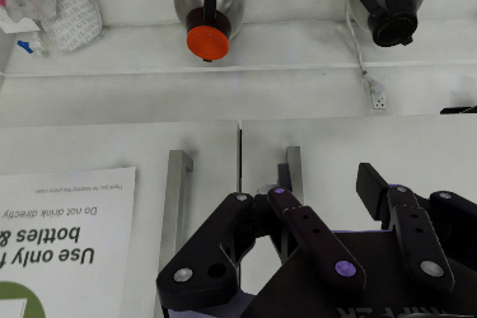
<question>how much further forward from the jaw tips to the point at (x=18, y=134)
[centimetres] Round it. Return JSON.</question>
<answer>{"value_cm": 10}</answer>
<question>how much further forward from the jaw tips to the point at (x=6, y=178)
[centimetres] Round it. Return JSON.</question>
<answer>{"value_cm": 7}</answer>
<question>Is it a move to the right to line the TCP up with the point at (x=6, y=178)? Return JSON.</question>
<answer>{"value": false}</answer>
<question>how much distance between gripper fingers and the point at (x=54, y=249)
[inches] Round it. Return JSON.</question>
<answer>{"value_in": 10}</answer>
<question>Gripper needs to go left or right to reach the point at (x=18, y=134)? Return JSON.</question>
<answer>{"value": "left"}</answer>
